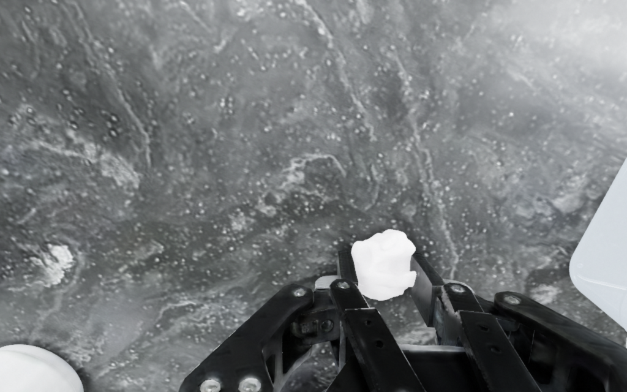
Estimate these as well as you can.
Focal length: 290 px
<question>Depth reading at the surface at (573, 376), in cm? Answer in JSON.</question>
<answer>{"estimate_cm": 10}</answer>
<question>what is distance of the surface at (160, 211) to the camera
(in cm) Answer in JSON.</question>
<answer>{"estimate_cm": 16}</answer>
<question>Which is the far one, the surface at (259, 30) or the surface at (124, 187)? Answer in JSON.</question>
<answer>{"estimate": "surface at (124, 187)"}</answer>
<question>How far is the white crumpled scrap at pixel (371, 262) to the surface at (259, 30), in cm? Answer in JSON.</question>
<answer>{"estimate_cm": 12}</answer>
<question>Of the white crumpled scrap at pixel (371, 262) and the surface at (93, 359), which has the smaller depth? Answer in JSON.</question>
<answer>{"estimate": "white crumpled scrap at pixel (371, 262)"}</answer>
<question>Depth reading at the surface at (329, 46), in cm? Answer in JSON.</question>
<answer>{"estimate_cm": 13}</answer>
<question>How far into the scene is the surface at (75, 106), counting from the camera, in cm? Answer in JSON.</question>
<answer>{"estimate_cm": 15}</answer>
